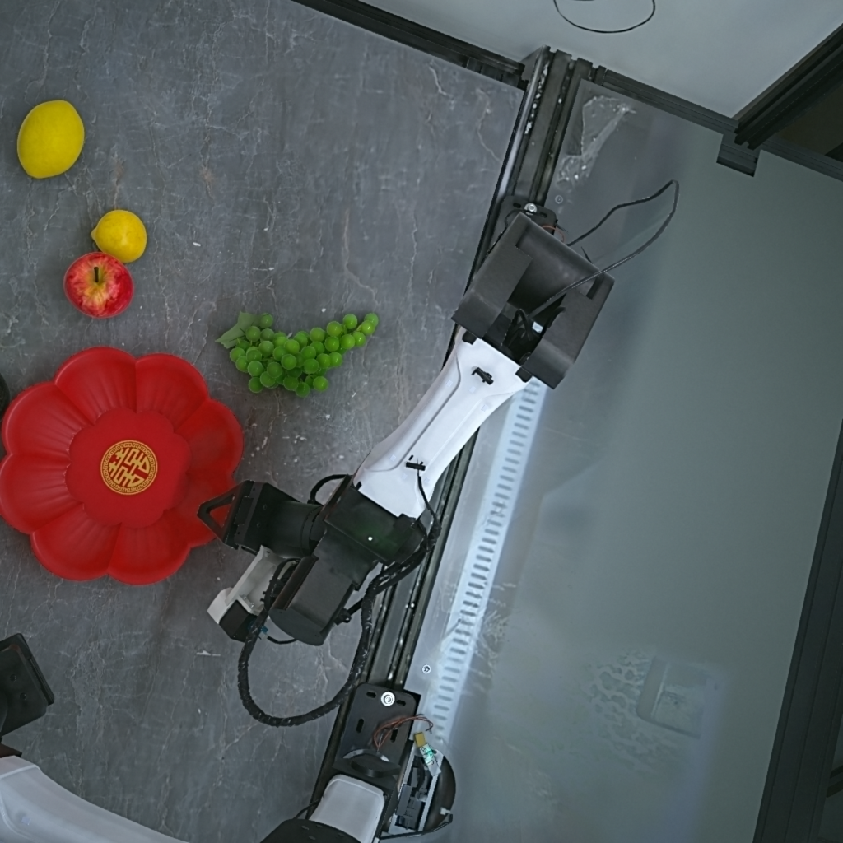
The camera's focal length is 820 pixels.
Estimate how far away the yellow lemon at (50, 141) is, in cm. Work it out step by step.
Real size ≈ 7.9 cm
Opposite edges: (50, 101), (50, 175)
Size in pixels = 175 − 101 = 74 px
Depth = focal length × real size ÷ size in pixels = 820 × 7.9 ÷ 74 = 87.5 cm
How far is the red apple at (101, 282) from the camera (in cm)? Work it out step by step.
Real size ≈ 6.8 cm
Opposite edges: (76, 308), (121, 263)
Size in pixels = √((121 − 76)² + (308 − 263)²) = 64 px
Depth = focal length × real size ÷ size in pixels = 820 × 6.8 ÷ 64 = 87.1 cm
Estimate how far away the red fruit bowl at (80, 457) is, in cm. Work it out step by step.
Real size ≈ 23.3 cm
Opposite edges: (3, 457), (232, 473)
Size in pixels = √((232 − 3)² + (473 − 457)²) = 230 px
Depth = focal length × real size ÷ size in pixels = 820 × 23.3 ÷ 230 = 83.1 cm
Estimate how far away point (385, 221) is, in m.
1.009
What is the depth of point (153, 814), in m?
0.883
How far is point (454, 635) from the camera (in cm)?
95.4
